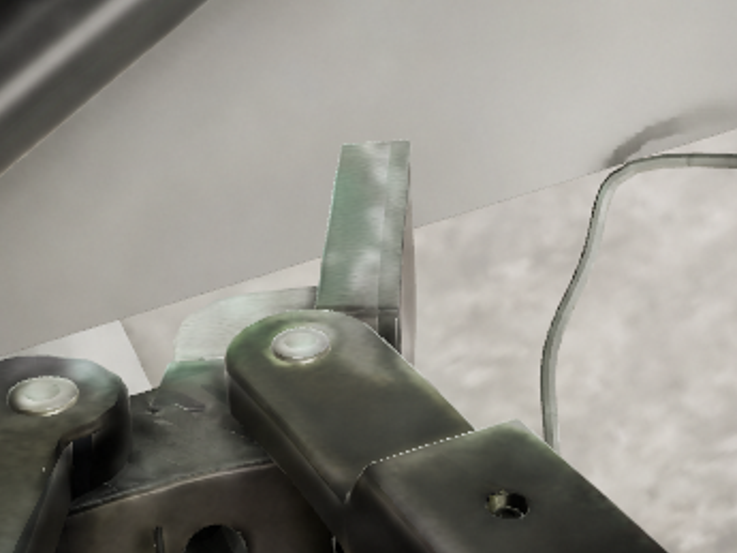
Would you say the spot at 644,210 sits under 80 centimeters away from the camera? Yes or no? No
Would you say the spot at 210,545 sits under 20 centimeters away from the camera? Yes or no? Yes
Would you say the spot at 99,340 sits under 50 centimeters away from the camera? Yes or no? No
Would you say the spot at 144,351 sits under 60 centimeters away from the camera? Yes or no? No
Would you say the spot at 306,80 sits under 20 centimeters away from the camera? Yes or no? No
Would you say the spot at 518,71 sits under 110 centimeters away from the camera? Yes or no? Yes
Camera-to-spot at 406,133 range? 47.5 centimeters
